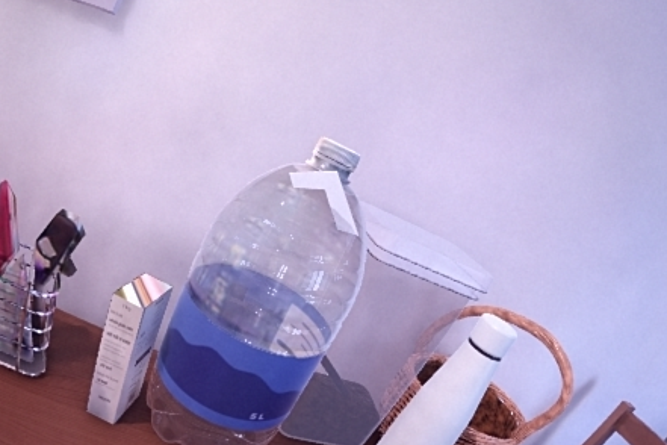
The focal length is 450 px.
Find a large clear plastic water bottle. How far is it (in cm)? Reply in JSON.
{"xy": [259, 242], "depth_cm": 33.6}
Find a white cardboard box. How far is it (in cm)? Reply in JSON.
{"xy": [142, 327], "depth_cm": 36.6}
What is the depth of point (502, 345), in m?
0.39
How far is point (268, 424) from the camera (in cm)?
39.7
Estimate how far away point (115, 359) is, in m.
0.37
